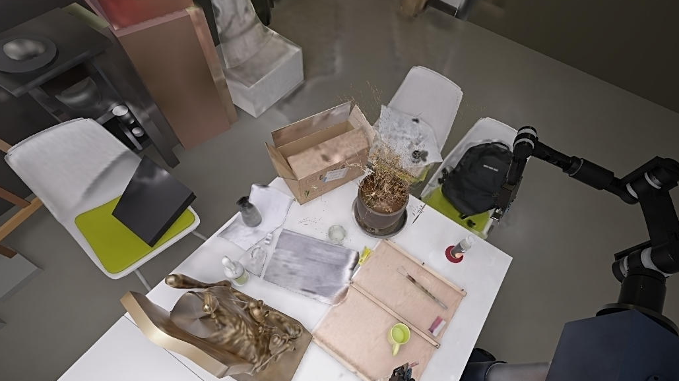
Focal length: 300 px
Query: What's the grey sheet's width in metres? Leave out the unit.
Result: 0.36
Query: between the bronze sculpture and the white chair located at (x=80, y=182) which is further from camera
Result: white chair
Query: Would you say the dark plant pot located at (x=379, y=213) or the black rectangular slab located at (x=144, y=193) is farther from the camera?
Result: black rectangular slab
